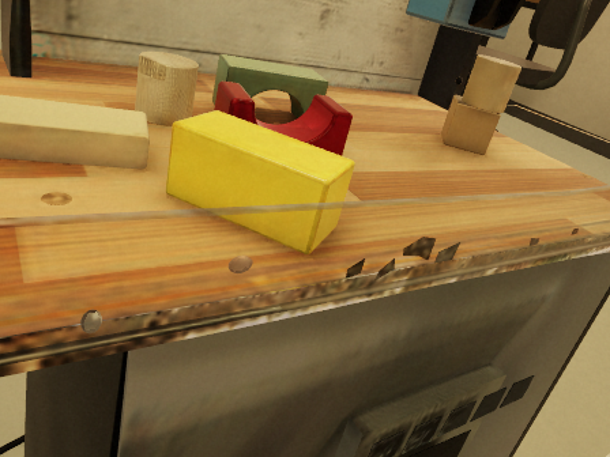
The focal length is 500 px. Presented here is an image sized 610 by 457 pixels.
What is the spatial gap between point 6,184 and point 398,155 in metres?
0.200

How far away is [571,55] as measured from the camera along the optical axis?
1690mm

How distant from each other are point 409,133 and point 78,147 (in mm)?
222

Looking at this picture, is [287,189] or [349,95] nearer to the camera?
[287,189]

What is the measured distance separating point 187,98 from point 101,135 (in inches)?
2.71

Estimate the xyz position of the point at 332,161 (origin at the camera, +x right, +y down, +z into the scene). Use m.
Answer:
(0.010, -0.024, 0.174)

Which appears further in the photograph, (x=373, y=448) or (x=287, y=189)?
(x=373, y=448)

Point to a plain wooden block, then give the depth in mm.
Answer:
[479, 93], 316 mm

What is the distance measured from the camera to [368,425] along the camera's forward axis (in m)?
0.240

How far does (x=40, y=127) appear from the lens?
0.180 metres

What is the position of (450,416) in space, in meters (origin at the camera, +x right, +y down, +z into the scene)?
(0.080, 0.104, 0.278)

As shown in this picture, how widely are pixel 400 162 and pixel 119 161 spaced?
0.154 meters

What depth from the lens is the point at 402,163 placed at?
0.921ft

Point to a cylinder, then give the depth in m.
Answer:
(170, 78), 0.237 m

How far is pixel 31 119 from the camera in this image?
0.601 feet

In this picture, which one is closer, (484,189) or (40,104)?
(40,104)

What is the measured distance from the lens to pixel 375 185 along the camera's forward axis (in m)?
0.242

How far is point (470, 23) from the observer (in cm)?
25.4

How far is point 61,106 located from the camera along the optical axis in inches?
7.89
